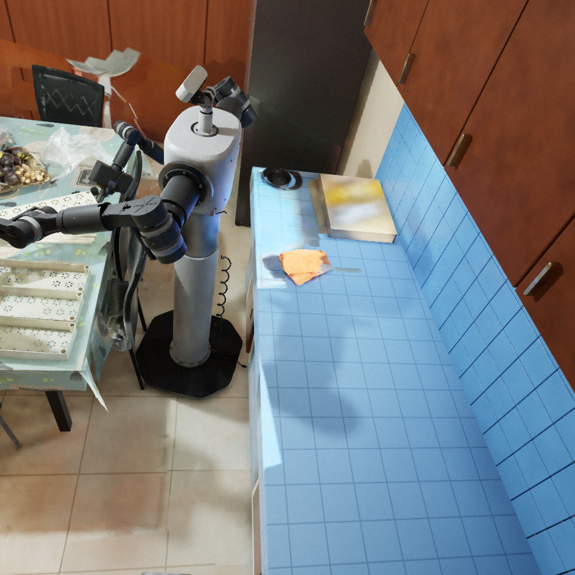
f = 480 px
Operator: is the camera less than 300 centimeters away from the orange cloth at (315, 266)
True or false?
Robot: true
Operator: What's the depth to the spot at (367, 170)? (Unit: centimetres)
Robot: 270 centimeters
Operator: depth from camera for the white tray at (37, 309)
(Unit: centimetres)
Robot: 175 centimeters
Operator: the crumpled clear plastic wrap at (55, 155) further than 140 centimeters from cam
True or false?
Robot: true
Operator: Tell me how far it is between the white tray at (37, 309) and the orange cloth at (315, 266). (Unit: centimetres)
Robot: 108 centimeters
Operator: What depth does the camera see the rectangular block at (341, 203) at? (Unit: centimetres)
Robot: 230 centimeters
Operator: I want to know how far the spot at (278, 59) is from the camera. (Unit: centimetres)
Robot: 245 centimeters
